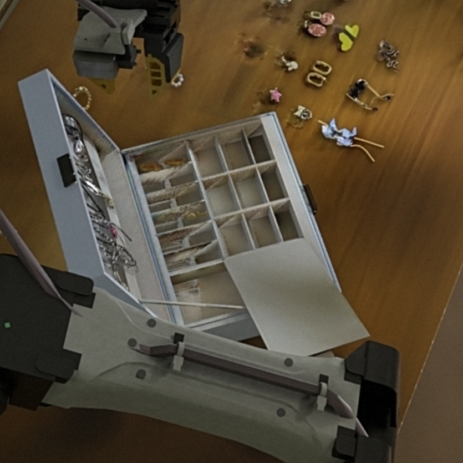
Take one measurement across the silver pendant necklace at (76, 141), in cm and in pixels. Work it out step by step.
Physical size ≈ 4.7 cm
Endpoints: (69, 114), (82, 160)
Size in the image = sqrt((82 - 69)^2 + (160 - 114)^2) = 48 px
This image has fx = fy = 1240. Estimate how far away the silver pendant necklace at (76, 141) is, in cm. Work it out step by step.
Depth = focal length * physical size / size in the image = 1240 * 4.7 / 48 = 121.4 cm
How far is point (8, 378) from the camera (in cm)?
69.0
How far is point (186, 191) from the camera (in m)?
1.316
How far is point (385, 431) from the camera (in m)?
0.805
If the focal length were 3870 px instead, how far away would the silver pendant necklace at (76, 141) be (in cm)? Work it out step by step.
Depth = focal length * physical size / size in the image = 3870 * 4.7 / 48 = 378.9 cm
